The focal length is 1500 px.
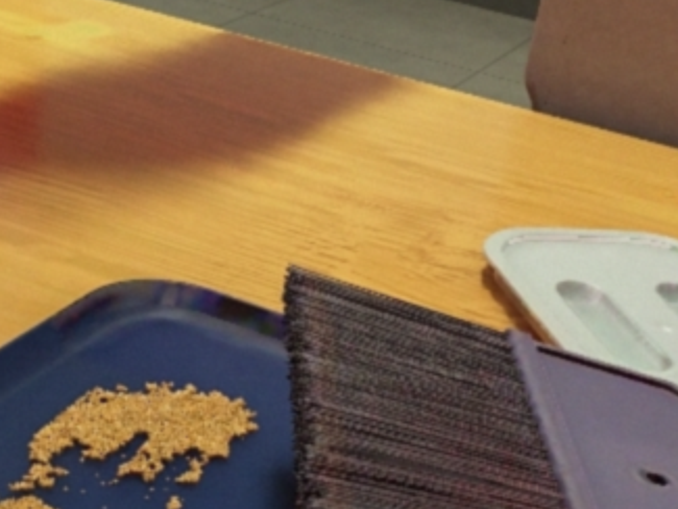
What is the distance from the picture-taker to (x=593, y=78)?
0.818 m

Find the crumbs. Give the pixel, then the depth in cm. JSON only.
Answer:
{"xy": [76, 426], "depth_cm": 43.5}

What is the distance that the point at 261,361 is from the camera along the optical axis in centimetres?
49.8

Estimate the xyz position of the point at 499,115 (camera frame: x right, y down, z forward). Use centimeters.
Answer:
(8.3, -7.1, 79.4)

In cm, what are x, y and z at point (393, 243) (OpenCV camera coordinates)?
(2.2, -0.4, 61.6)

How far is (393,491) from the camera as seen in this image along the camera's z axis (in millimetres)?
322

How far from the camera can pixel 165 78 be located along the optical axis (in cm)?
76.9

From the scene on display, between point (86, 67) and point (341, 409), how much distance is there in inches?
18.11

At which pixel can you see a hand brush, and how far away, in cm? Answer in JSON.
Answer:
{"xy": [649, 507], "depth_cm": 36.0}

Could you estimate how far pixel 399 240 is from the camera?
62.0cm

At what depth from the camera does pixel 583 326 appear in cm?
54.6

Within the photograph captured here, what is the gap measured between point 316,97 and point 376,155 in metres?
0.081

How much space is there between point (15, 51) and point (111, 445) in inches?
15.45

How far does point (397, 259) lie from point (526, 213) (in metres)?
0.093

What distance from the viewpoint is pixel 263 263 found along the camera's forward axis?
1.896 feet

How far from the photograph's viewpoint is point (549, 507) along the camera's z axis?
337 millimetres
